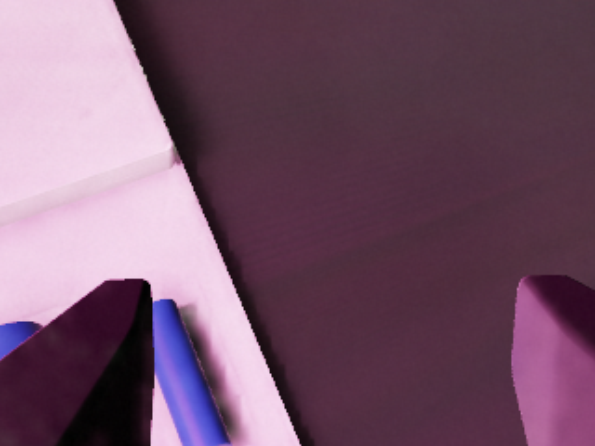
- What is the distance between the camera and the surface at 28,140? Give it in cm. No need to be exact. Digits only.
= 40
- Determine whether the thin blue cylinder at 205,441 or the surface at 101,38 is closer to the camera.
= thin blue cylinder at 205,441
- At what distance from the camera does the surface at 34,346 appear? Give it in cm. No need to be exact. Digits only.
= 9
